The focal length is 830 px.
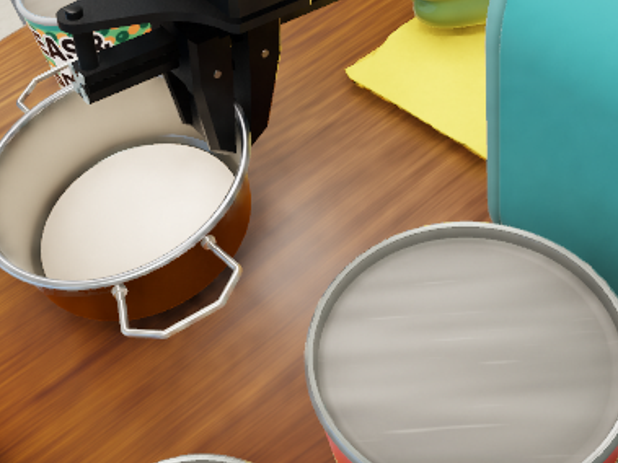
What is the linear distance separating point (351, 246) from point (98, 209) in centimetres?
9.7

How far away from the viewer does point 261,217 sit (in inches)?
12.32

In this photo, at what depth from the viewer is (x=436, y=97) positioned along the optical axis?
1.067 feet

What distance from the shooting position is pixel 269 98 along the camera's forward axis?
284 millimetres

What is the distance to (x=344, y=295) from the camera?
188mm

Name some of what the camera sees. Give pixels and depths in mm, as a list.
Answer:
- pot [83, 180]: 321 mm

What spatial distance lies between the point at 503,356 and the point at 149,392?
140mm

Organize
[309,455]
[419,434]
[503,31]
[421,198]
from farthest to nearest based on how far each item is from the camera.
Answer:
1. [421,198]
2. [309,455]
3. [503,31]
4. [419,434]

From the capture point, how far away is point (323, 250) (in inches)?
11.75

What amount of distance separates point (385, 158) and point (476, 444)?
0.566 feet

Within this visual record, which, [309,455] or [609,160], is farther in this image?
[309,455]

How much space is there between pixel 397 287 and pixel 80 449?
13.5 centimetres

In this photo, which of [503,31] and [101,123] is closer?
[503,31]

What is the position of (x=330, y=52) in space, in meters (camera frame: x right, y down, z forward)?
(0.009, -0.079, 0.365)

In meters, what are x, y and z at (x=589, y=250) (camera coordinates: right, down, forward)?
(0.069, 0.004, 0.212)

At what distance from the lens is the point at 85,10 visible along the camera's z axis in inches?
9.22

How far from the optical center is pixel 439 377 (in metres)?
0.172

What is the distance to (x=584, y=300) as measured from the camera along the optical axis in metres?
0.178
